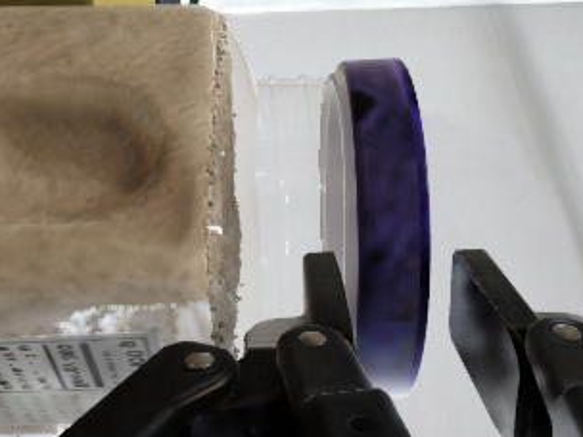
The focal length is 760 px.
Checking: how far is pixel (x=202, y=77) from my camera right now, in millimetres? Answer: around 191 mm
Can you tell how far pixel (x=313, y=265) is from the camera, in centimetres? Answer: around 15.6 cm
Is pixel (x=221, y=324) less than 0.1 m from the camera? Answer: no
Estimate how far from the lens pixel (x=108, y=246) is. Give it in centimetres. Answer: around 16.6 cm
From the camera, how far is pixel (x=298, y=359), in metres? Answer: around 0.116 m
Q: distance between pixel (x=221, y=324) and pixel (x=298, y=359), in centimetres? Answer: around 6.7 cm
